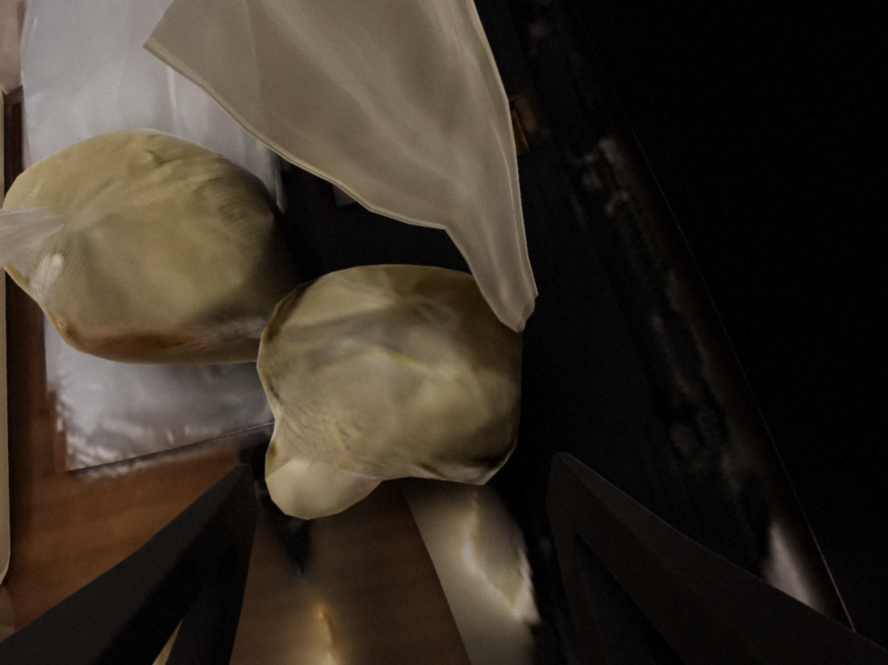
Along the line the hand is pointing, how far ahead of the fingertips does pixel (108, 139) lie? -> 6.6 cm.
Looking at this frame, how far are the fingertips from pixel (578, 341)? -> 7.0 cm.
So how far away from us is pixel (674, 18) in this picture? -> 10.5 cm.
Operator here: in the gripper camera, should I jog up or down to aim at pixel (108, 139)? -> Up.
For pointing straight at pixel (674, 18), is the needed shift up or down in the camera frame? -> Up.
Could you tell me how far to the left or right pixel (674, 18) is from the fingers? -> 5.6 cm to the right.
